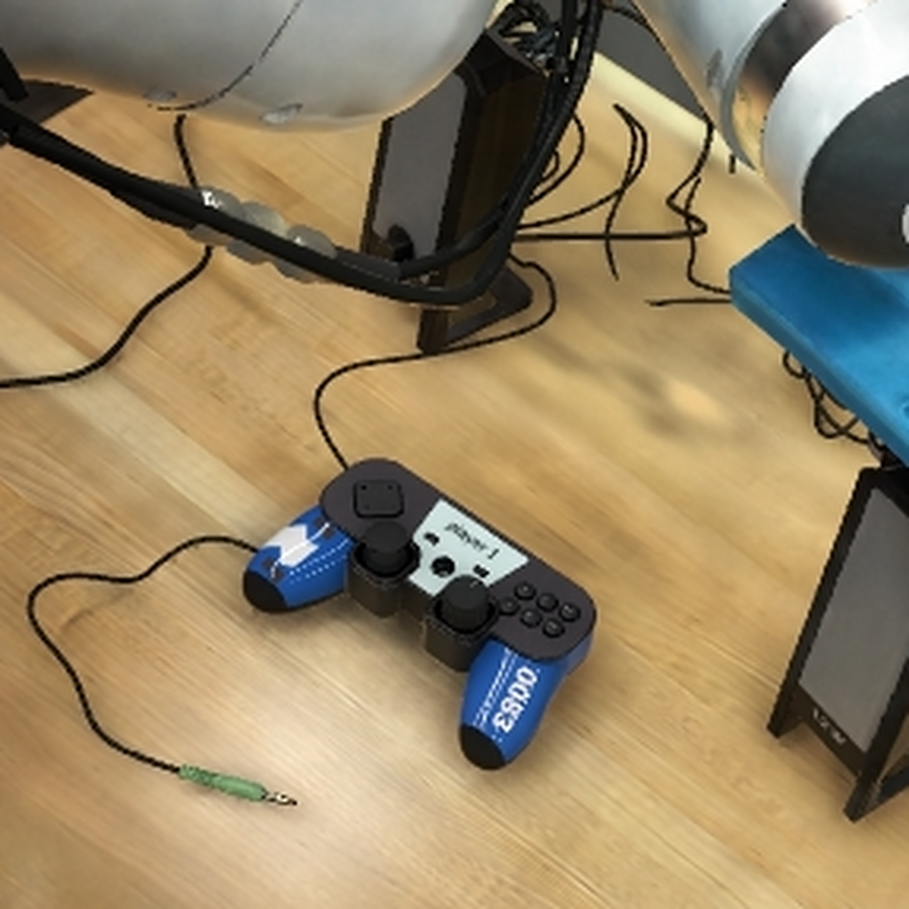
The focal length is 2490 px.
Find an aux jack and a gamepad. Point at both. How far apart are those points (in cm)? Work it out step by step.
Aux jack: pixel (241, 784), depth ≈ 105.5 cm
Gamepad: pixel (351, 538), depth ≈ 111.0 cm
Gap across the image ≈ 10.9 cm
Depth gap = 111.0 - 105.5 = 5.5 cm
Total distance = √(gap across the image² + depth gap²) = √(10.9² + 5.5²) = 12.2 cm
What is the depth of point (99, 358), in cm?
120.6
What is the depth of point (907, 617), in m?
1.020
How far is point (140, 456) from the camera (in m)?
1.171
